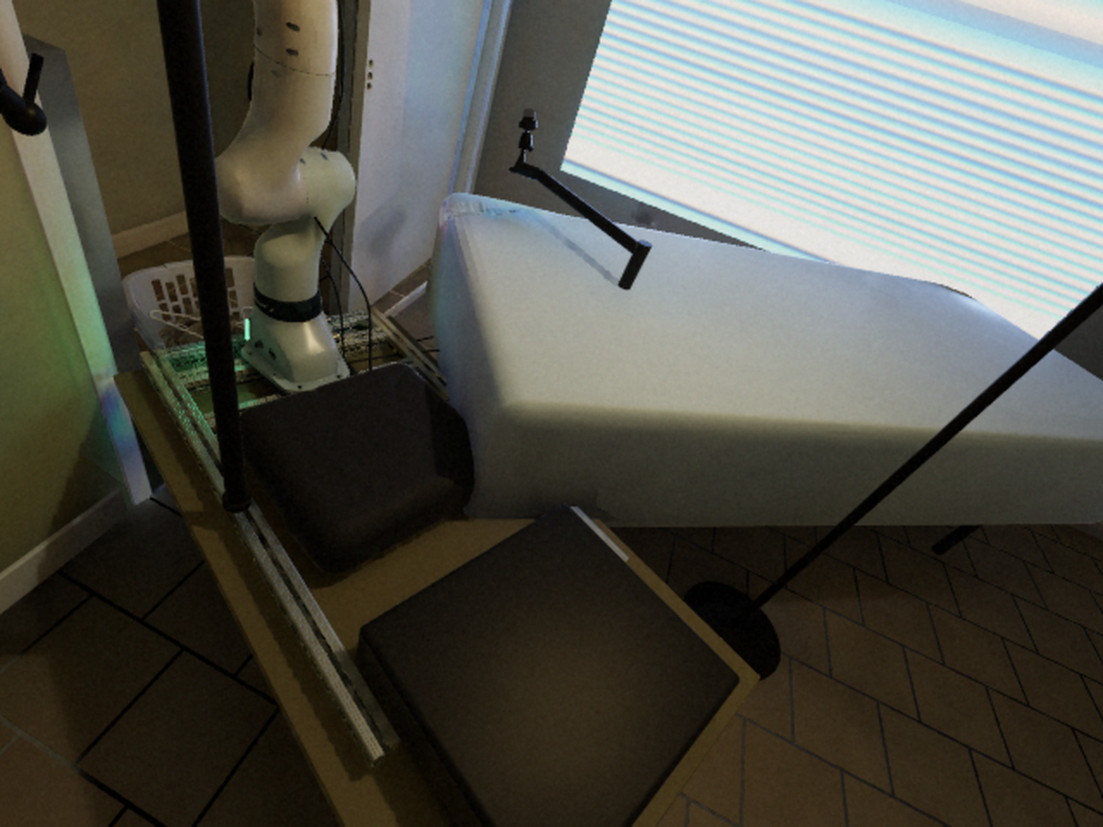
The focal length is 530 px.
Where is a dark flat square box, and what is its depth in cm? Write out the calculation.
Location: (605, 690)
Edges: (425, 770), (677, 615)
Apparent size = √((677 - 425)² + (770 - 615)²) = 296 px
Physical size ≈ 40.6 cm
Depth = focal length × physical size / apparent size = 530 × 40.6 / 296 = 72.7 cm
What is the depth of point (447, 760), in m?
0.583
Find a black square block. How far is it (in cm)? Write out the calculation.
Location: (392, 478)
Edges: (272, 503), (450, 404)
Apparent size = √((450 - 272)² + (503 - 404)²) = 204 px
Physical size ≈ 34.6 cm
Depth = focal length × physical size / apparent size = 530 × 34.6 / 204 = 89.9 cm
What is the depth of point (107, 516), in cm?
113.0
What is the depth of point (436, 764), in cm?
60.0
